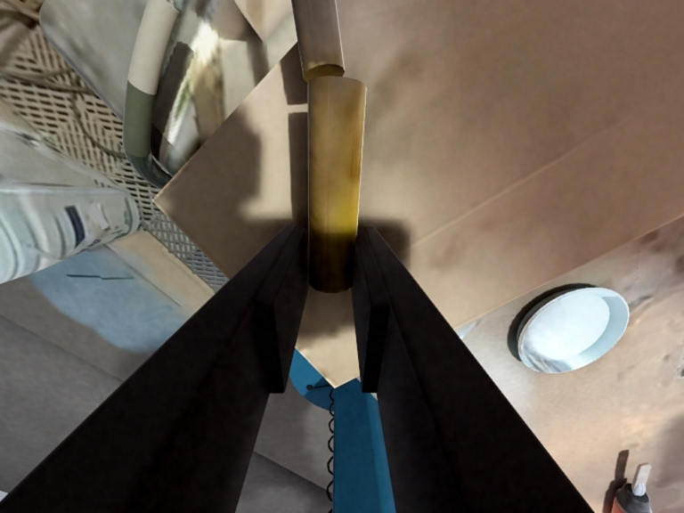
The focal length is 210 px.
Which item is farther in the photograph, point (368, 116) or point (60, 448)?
point (368, 116)

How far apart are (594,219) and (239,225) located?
0.145 metres

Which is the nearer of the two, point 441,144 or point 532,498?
point 532,498

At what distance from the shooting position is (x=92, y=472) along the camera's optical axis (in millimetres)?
14

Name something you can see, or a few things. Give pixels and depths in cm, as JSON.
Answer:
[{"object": "white round dish", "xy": [556, 330], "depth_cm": 18.3}, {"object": "thick hose", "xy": [137, 122], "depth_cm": 10.2}, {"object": "yellow cylinder", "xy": [346, 109], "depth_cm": 4.6}]

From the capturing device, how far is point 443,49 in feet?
0.214

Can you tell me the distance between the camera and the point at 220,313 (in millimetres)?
29

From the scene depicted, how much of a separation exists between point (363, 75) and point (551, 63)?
0.060 m

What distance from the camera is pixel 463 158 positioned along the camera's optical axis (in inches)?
3.04

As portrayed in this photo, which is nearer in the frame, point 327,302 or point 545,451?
point 545,451

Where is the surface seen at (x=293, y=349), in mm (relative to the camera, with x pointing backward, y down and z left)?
(-51, 22, 12)

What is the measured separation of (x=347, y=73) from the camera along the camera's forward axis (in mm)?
66

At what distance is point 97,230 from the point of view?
724mm

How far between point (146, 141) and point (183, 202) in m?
0.068

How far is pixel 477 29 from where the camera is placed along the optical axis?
64 mm

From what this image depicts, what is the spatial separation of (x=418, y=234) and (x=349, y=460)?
0.693m

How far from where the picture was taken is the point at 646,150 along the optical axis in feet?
0.257

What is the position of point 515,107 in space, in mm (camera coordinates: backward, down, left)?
(-72, -50, -59)
